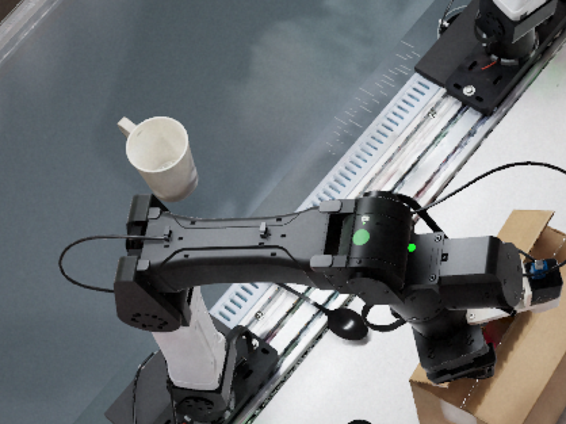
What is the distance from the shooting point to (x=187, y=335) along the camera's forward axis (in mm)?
1454

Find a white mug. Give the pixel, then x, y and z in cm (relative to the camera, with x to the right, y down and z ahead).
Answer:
(160, 163), at (-16.2, -6.4, 190.0)

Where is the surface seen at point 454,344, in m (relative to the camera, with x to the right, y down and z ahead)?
(0.160, 0.124, 1.345)

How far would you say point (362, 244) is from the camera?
3.993 ft

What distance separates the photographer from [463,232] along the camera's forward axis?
5.887 feet

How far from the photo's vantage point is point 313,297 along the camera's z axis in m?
1.786

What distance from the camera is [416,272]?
1.251m

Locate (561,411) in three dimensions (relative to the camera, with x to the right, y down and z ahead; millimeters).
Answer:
(319, 229, 1655)

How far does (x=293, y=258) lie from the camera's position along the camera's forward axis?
1.239m

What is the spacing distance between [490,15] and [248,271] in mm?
636

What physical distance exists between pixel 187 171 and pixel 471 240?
2.170ft

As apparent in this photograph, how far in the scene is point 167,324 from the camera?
1.370 m

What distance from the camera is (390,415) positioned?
170.0cm
